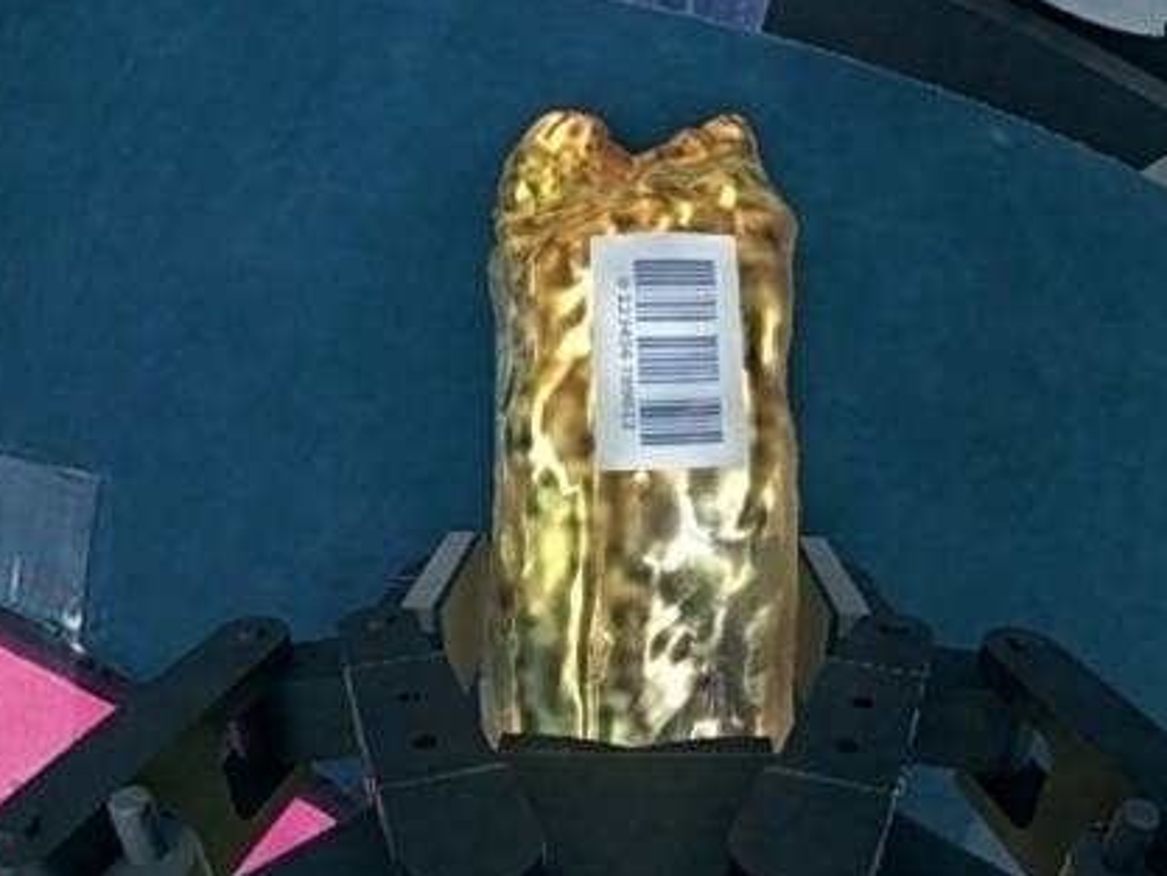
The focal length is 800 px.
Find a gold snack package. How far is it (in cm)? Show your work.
Position in the image: (670, 281)
Edges: (495, 430), (794, 435)
Apparent span = √((794 - 495)² + (435 - 430)²) = 299 px
Real span ≈ 5.0 cm
Depth = focal length · real span / apparent span = 800 · 5.0 / 299 = 13.4 cm
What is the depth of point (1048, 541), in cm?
18.5
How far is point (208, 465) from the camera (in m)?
0.179
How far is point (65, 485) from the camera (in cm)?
17.7
